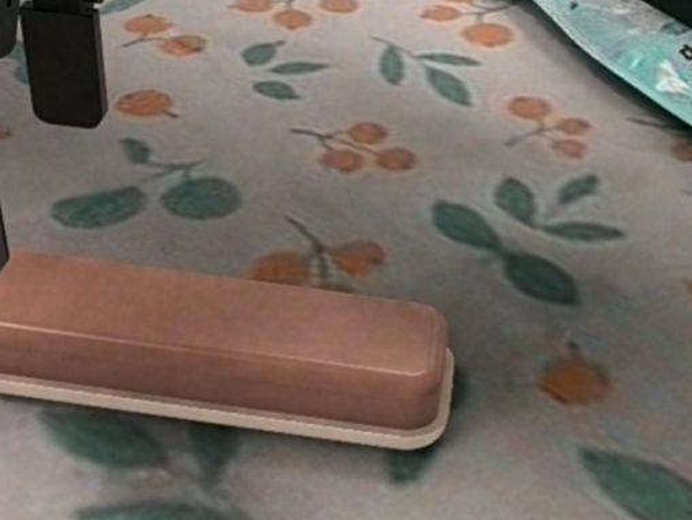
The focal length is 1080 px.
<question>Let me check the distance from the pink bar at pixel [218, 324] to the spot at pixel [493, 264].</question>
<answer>Approx. 121 mm</answer>
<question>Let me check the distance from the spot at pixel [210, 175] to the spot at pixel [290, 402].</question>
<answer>Approx. 148 mm</answer>
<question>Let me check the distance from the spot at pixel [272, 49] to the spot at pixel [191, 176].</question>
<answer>Approx. 121 mm</answer>
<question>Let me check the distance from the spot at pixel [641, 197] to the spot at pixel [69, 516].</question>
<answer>Approx. 266 mm</answer>
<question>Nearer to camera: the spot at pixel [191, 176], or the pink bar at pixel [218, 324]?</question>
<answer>The pink bar at pixel [218, 324]</answer>
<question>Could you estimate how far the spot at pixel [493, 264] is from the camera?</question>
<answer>Approx. 404 mm</answer>
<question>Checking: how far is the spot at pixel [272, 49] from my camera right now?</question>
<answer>Approx. 537 mm</answer>
